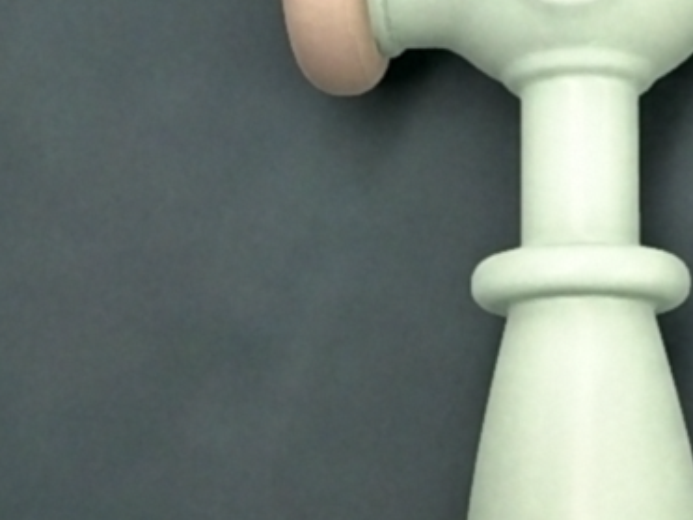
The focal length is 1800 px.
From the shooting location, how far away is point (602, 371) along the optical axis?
20.8 cm

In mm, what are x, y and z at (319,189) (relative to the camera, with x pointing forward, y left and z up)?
(247, 4, 10)

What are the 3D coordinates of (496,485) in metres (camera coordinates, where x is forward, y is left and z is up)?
(0.209, -0.017, -0.026)

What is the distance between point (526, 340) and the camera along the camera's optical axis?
8.39 inches

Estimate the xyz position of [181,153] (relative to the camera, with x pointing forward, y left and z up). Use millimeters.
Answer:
(251, 22, 15)

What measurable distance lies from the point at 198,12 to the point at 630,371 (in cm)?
8.6

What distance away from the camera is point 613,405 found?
0.677ft

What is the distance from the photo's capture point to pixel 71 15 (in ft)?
0.845

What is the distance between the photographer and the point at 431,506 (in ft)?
0.774

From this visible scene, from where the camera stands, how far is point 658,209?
240 mm

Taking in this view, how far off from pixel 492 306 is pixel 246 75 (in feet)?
0.179

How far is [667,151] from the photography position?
24.2 cm

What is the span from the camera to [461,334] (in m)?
0.240

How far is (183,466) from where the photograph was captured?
24.1cm
